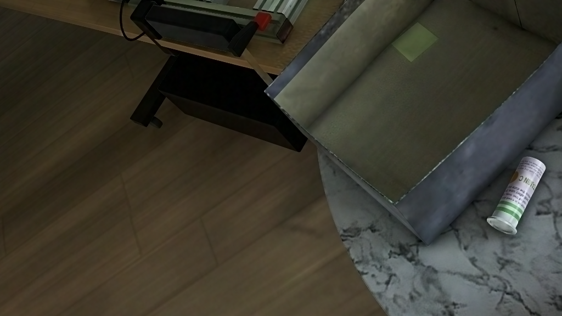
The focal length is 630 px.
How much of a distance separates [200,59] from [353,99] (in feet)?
3.574

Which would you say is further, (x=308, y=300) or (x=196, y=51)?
(x=308, y=300)

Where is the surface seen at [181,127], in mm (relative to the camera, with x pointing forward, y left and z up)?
(2188, 345, 106)

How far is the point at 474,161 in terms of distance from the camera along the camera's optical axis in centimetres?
70.0

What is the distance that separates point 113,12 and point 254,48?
1.459 feet

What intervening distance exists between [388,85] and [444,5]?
0.149 meters

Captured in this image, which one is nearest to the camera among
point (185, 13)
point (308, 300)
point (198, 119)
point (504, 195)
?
point (504, 195)

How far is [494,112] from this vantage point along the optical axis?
663mm

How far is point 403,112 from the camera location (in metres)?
0.857

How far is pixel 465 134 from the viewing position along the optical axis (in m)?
0.796

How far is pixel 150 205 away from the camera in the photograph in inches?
81.84

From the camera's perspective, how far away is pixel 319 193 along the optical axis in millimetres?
1782

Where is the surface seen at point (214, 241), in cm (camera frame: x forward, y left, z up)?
(187.8, 19.8, -24.9)

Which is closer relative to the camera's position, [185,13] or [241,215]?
[185,13]

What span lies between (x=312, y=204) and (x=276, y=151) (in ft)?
0.796

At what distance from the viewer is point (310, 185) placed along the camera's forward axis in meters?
1.811

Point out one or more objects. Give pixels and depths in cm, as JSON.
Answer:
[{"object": "white green tube", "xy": [536, 169], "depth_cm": 70.8}, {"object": "black rectangular bar", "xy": [222, 35], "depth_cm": 107.6}]

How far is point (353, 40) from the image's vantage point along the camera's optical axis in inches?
34.87
